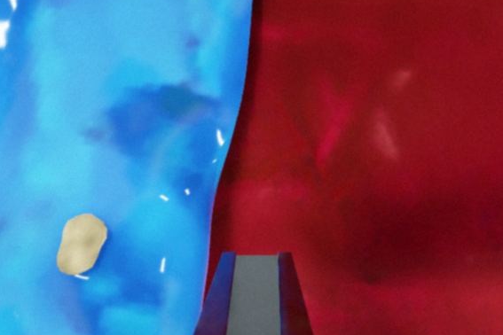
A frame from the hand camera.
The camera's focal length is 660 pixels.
Question: Give the horizontal offset in the image from the fingertips to the spot at 138,188. [mm] Positive means right.
Answer: -55

Question: vertical offset, wrist-cam image, gripper line to the spot at 138,188
[mm] Count down as positive.
Answer: -7

Question: Sideways, where's the spot at 97,134 compared to the fingertips, in mm? Positive means right.
Answer: -80

Question: how far do I still have to push forward to be even with the spot at 37,237
[mm]
Answer: 84

Question: To line the tool tip up with the spot at 97,134, do you move up or down in the image?
Answer: up

Question: Sideways, where's the spot at 37,237 compared to the fingertips, in mm? Use signs: + is right.
Answer: -101

Question: Along the direction of approach, how far does the spot at 97,134 lie ahead of the tips, in mm?
Answer: 120

